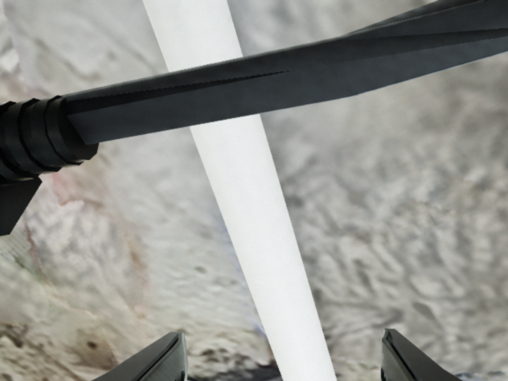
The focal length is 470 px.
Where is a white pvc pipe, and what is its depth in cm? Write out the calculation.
Position in the image: (273, 286)
Opposite edges: (239, 263), (298, 246)
Size in the image = √((298 − 239)² + (263 − 246)²) = 61 px
Real size ≈ 2.9 cm
Distance = focal length × real size ÷ size in the image = 470 × 2.9 ÷ 61 = 22.3 cm
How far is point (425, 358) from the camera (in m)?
0.12
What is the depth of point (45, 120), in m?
0.04
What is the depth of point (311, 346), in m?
0.24
